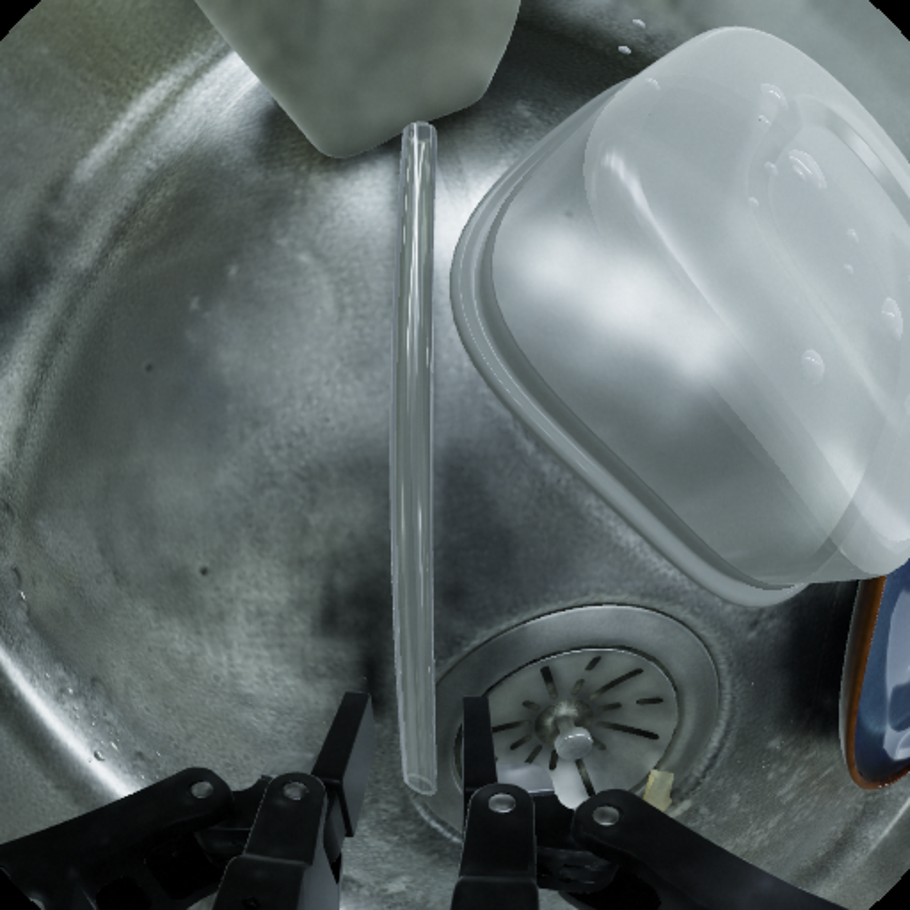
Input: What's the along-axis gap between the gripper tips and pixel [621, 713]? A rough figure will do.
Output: 3 centimetres
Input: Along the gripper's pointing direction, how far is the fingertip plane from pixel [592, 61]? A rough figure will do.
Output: 1 centimetre
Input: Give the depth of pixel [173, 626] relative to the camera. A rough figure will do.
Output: 11 centimetres
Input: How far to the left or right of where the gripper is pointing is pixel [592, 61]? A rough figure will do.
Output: 6 centimetres to the right
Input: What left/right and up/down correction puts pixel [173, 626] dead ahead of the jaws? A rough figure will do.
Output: 8 centimetres to the left, 2 centimetres up
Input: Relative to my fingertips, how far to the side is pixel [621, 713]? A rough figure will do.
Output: 7 centimetres to the right
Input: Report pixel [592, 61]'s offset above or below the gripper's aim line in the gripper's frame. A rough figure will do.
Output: 23 centimetres up
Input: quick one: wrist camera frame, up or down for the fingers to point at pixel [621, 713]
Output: down
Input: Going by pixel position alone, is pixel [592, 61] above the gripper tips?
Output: yes
